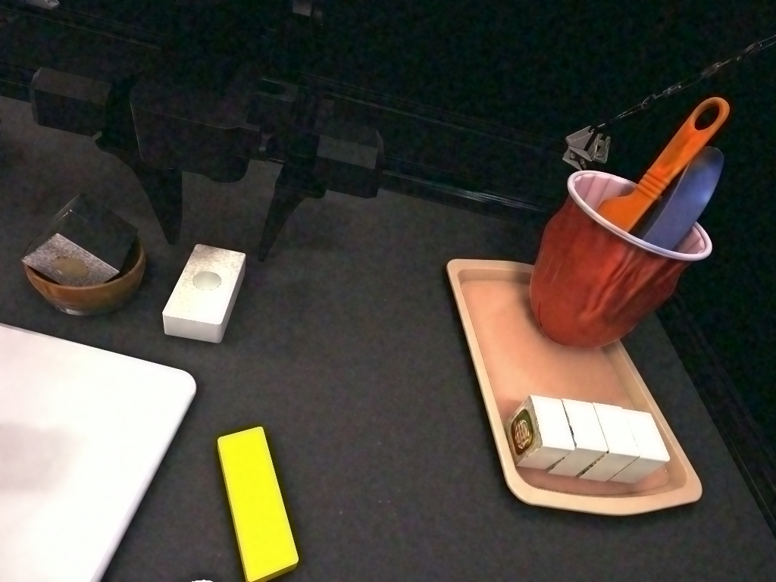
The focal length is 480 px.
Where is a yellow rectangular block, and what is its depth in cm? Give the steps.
Position in the image: (261, 518)
Opposite edges: (242, 431), (273, 578)
Apparent size = √((273 - 242)² + (578 - 431)²) = 150 px
True size ≈ 7.6 cm
Depth = focal length · true size / apparent size = 480 · 7.6 / 150 = 24.3 cm
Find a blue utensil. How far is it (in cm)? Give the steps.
Position in the image: (705, 167)
Opposite edges: (667, 187), (703, 209)
Apparent size = √((703 - 667)² + (209 - 187)²) = 42 px
True size ≈ 2.9 cm
Depth = focal length · true size / apparent size = 480 · 2.9 / 42 = 33.1 cm
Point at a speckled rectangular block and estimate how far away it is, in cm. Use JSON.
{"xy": [217, 290], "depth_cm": 31.9}
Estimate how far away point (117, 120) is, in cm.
25.7
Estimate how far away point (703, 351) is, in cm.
42.2
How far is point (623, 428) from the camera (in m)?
0.30
